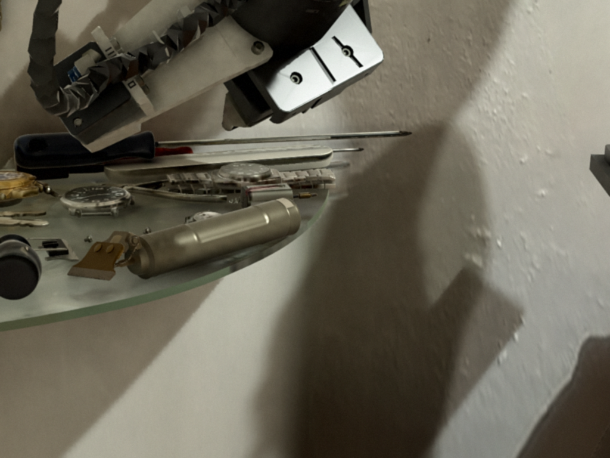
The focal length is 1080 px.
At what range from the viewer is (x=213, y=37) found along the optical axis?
1.531 ft

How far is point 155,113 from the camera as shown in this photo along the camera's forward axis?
468 millimetres

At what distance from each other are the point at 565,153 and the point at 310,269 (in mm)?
238

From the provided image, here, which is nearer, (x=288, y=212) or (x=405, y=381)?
(x=288, y=212)

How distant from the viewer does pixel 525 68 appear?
878 mm

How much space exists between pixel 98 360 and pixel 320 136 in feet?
0.83

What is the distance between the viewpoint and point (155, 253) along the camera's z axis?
0.57m

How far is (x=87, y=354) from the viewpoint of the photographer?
0.85 meters

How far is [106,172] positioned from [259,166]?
4.12 inches

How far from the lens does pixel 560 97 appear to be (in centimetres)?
89.7

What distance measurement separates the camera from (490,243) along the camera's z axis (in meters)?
0.93

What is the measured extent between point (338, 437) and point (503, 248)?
0.717 feet

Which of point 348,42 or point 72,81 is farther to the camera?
point 348,42

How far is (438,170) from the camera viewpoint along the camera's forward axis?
34.95 inches

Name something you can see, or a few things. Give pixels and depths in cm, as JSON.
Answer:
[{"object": "metal cylinder", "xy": [162, 251], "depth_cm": 57.1}, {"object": "long blue handled screwdriver", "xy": [63, 145], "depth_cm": 73.6}]

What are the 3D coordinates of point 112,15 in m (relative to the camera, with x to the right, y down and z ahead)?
(-0.136, -0.151, 0.769)

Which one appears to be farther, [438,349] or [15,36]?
[438,349]

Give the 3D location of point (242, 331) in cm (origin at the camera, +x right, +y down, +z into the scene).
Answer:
(-5.1, 8.4, 88.6)
